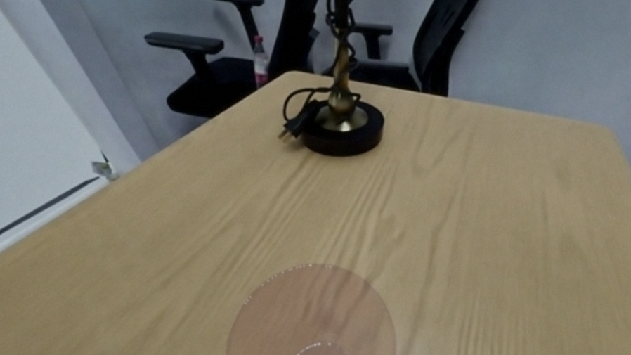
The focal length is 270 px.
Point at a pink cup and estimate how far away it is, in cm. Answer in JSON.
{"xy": [327, 353], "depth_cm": 20.1}
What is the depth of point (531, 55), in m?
1.233
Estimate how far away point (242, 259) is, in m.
0.264
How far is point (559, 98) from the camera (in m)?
1.295
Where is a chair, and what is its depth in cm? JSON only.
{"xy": [207, 86], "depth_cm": 101.9}
